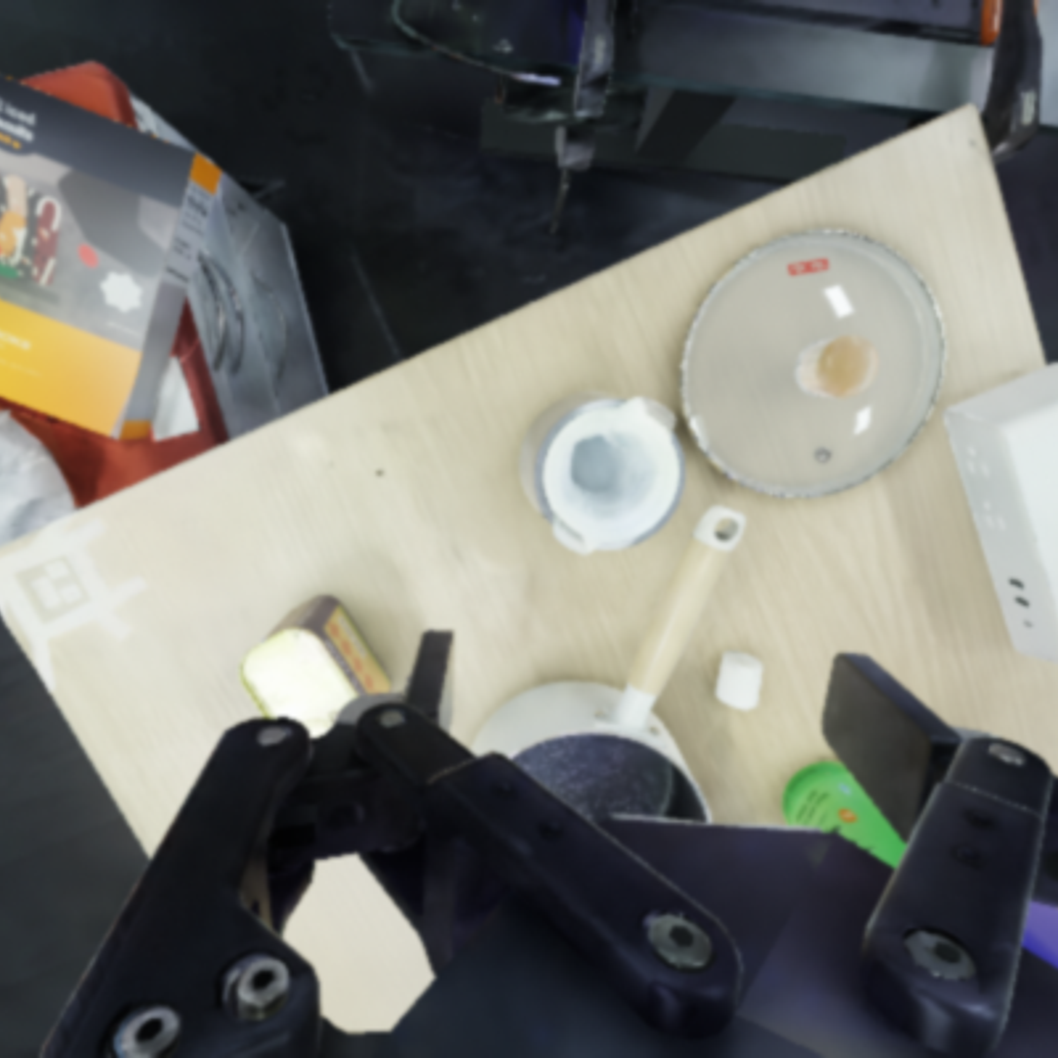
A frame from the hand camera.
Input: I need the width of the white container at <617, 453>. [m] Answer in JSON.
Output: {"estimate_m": 0.08}
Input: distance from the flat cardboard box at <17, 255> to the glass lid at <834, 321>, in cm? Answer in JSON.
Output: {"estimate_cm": 64}
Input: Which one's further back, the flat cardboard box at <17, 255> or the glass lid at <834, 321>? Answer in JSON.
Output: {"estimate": "flat cardboard box"}
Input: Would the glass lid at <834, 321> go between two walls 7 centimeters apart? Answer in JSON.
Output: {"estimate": false}
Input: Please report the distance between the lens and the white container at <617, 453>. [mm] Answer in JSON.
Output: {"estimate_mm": 426}
